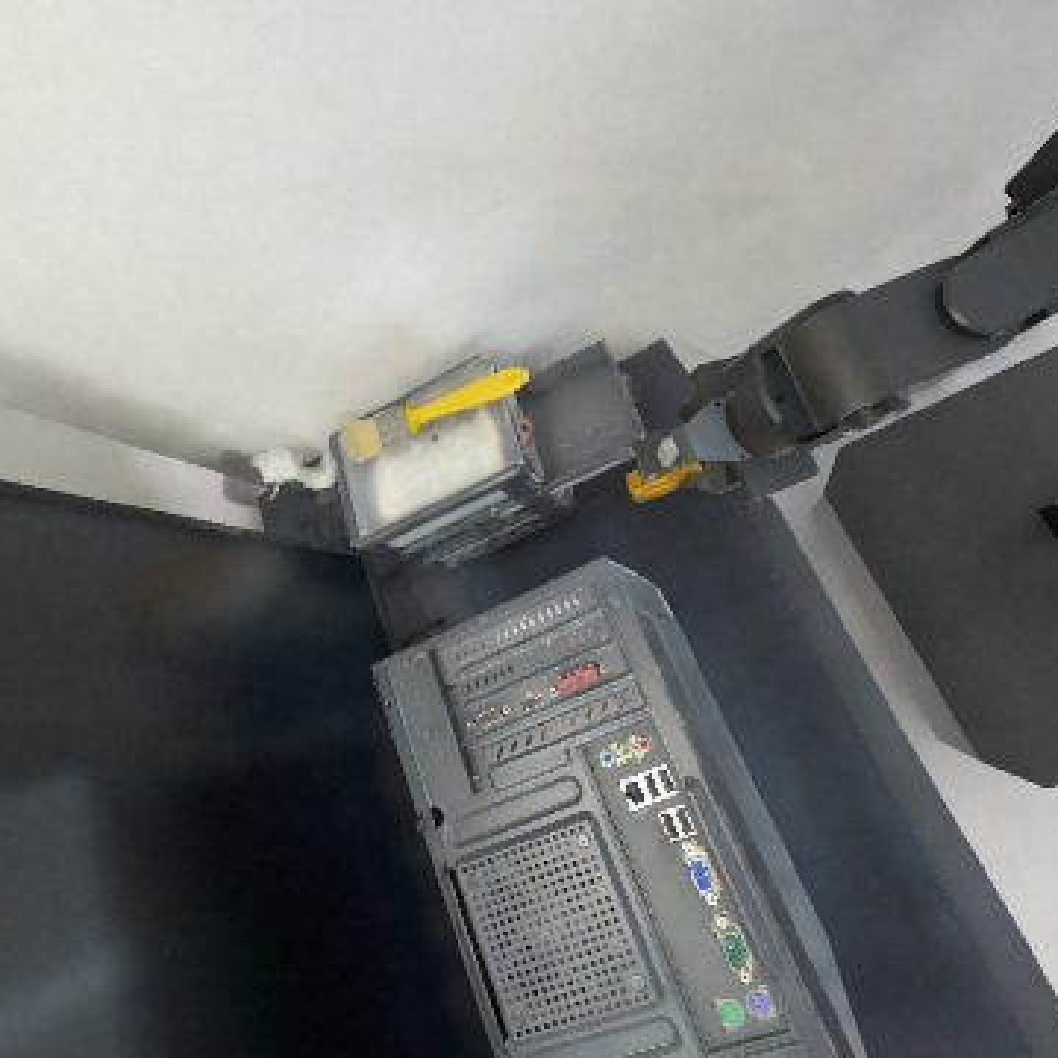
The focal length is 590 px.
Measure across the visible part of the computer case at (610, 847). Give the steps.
Actual span ~ 22.3 cm
Edges: (447, 902), (760, 798)
Span in pixels = sqrt((760 - 447)**2 + (902 - 798)**2) = 330 px
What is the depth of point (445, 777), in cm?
35.6
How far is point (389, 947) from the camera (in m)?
0.409
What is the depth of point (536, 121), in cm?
38.1
